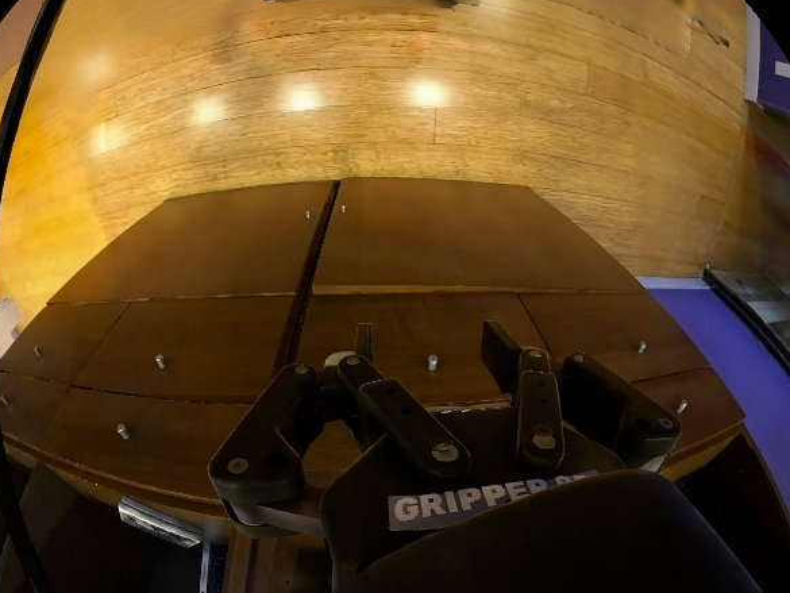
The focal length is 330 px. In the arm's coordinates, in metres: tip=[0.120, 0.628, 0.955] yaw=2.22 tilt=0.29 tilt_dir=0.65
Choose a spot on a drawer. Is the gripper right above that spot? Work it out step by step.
Drawer: pixel (201, 369)
Spot straight below the gripper: (378, 128)
Gap right in the picture ≈ -0.261 m
Gap up in the picture ≈ -0.191 m
Picture right, in the arm's axes = (cos(yaw), sin(yaw)) = (cos(2.22), sin(2.22)) = (-0.605, 0.797)
Picture up, in the arm's axes = (-sin(yaw), cos(yaw)) = (-0.797, -0.605)
Move = gap right · picture right + gap up · picture up = -0.261 · (-0.605, 0.797) + (-0.191) · (-0.797, -0.605) = (0.310, -0.092) m
New position = tip + move = (0.120, 0.628) + (0.310, -0.092) = (0.430, 0.536) m
Distance to move = √(0.310² + (-0.092)²) = 0.323 m
Lined up (within 0.02 m)? 0.323 ≥ 0.02, so no
